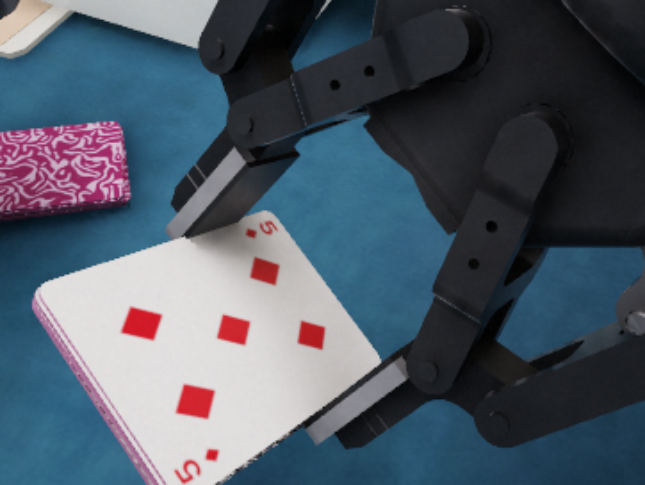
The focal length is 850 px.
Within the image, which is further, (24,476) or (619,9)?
(24,476)

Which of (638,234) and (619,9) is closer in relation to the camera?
(619,9)

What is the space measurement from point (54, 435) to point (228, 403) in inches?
5.18

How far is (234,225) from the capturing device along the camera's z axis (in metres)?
0.24

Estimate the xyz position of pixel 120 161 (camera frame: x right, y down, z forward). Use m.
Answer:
(-0.095, -0.038, 0.398)

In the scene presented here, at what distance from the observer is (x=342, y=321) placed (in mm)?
244

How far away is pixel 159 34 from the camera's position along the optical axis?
48.1 centimetres

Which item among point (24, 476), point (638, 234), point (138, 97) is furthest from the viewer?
point (138, 97)

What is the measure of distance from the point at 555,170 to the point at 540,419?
0.05 meters

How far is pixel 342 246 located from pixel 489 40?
21.3 cm

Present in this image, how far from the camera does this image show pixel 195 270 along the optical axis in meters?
0.22

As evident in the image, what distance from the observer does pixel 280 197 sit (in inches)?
15.56

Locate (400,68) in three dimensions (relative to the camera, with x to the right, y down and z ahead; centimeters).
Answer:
(1.6, -3.5, 17.1)

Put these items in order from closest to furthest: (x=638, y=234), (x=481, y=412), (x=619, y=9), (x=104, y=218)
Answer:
1. (x=619, y=9)
2. (x=638, y=234)
3. (x=481, y=412)
4. (x=104, y=218)

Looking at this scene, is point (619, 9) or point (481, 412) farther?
point (481, 412)

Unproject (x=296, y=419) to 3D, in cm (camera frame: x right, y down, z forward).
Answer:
(-0.6, 4.4, 20.9)

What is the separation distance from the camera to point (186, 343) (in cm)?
20.2

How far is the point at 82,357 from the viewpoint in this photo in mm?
181

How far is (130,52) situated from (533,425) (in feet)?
1.19

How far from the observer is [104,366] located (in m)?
0.18

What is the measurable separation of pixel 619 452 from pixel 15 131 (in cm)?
30.5

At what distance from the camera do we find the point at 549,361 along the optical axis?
0.20m

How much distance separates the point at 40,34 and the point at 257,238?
0.30 m
